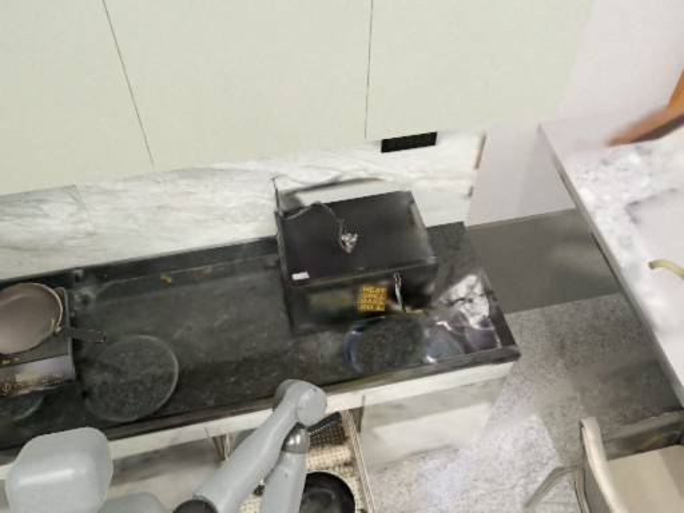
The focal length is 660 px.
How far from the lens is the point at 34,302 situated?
201.5cm

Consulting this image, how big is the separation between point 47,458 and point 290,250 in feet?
3.192

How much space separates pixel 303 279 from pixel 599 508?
42.23 inches

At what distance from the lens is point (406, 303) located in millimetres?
2042

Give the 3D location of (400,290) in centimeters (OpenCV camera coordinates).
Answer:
(17.4, 10.2, 197.3)

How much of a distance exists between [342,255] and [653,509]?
1.284 meters

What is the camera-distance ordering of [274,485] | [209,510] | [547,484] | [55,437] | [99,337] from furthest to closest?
[547,484] > [99,337] > [274,485] > [209,510] > [55,437]

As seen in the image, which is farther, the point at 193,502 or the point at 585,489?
the point at 585,489

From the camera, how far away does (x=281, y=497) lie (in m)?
1.479

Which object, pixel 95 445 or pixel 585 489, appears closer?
pixel 95 445

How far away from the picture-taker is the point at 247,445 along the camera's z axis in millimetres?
1447

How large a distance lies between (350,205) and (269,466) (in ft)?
2.862

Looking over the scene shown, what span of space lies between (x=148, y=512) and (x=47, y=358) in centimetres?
75.2

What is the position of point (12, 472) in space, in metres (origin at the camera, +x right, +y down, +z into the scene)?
(-0.530, 0.347, 1.063)

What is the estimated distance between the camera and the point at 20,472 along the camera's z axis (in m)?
1.058

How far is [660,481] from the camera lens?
2.145 m

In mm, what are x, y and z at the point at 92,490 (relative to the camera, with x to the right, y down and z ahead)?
(-408, 384, 1081)

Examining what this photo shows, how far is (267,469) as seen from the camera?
1447mm

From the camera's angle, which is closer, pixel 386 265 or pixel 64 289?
pixel 386 265

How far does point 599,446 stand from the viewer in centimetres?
182.6

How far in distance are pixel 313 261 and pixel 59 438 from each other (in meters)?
0.912

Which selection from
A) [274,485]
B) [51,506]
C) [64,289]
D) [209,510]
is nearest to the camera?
[51,506]

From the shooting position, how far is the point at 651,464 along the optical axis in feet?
7.150
